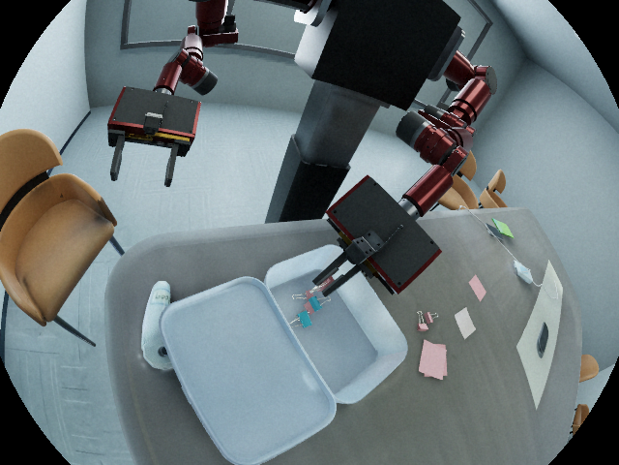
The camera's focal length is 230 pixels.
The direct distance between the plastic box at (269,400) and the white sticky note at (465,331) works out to 0.51 meters.
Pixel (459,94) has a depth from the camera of 0.46 meters.
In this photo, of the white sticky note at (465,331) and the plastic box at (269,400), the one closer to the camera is the plastic box.
